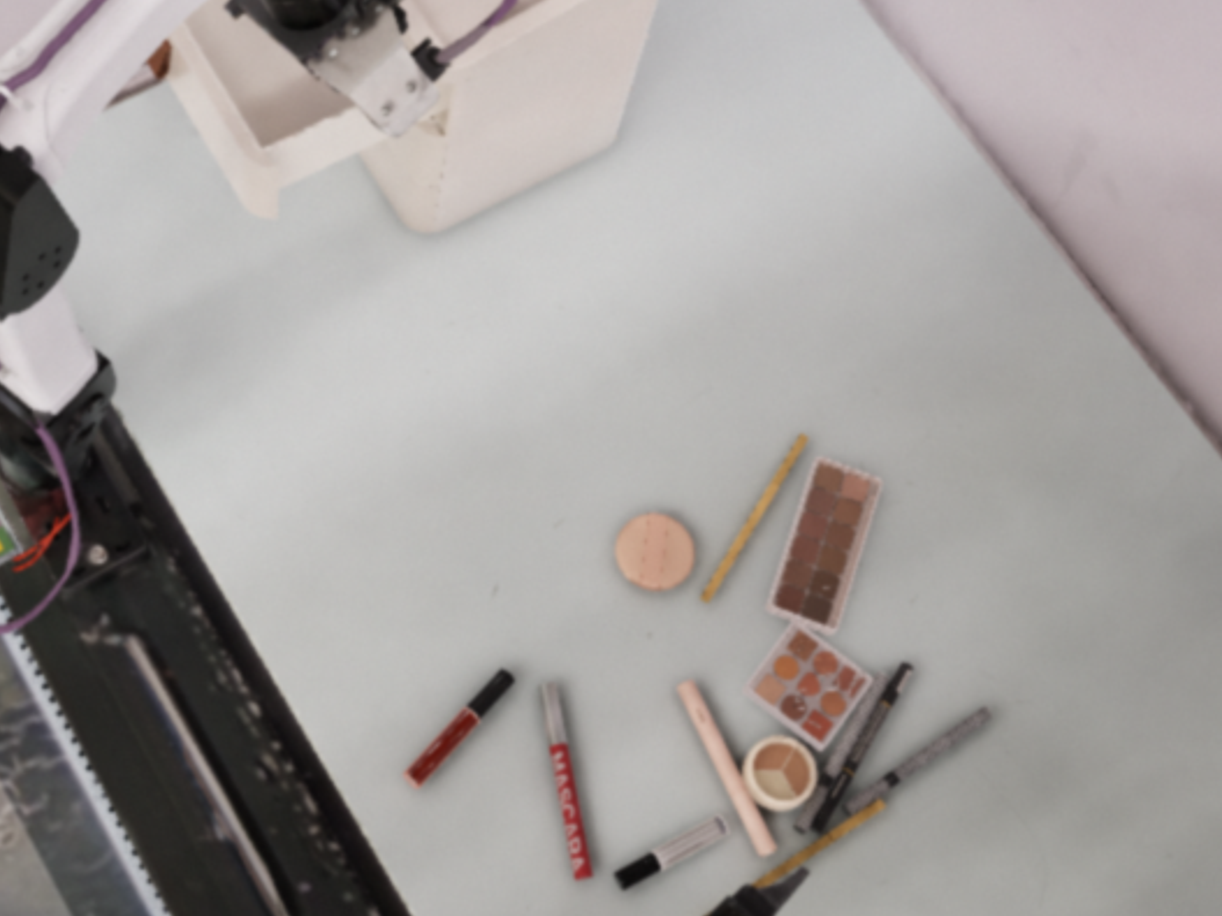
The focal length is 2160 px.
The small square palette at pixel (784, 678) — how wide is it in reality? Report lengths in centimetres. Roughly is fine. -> Somewhere near 7 centimeters.
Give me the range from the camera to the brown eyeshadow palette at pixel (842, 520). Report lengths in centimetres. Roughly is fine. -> I'd say 159 centimeters.
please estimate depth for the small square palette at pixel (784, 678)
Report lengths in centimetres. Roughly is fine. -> Roughly 154 centimeters from the viewpoint.
